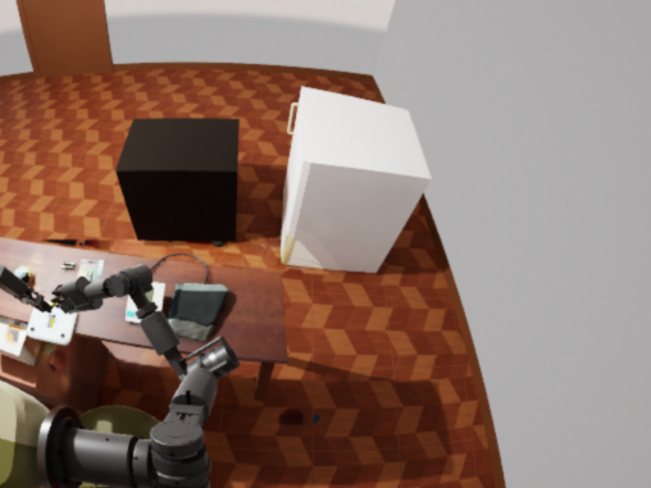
From the lens, the point at 174,138 is about 173 centimeters away.
Looking through the camera, the point at 31,269 is about 103 centimeters away.
The distance from the camera to the point at 173,441 is 46 centimeters.
